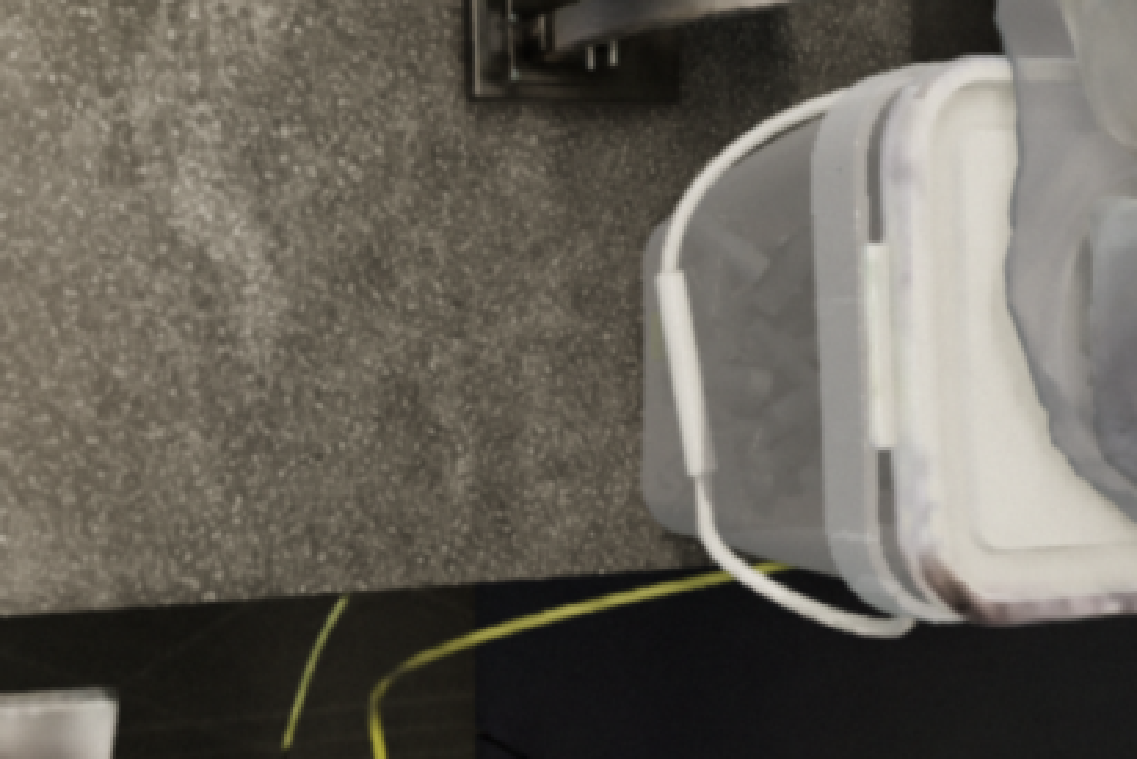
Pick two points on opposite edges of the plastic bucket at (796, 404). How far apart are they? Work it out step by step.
True size ≈ 20.4 cm
Opposite edges: (782, 113), (804, 615)
Apparent size = √((804 - 782)² + (615 - 113)²) = 502 px
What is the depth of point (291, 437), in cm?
60.1
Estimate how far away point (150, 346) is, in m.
0.576
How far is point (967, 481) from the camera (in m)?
0.461
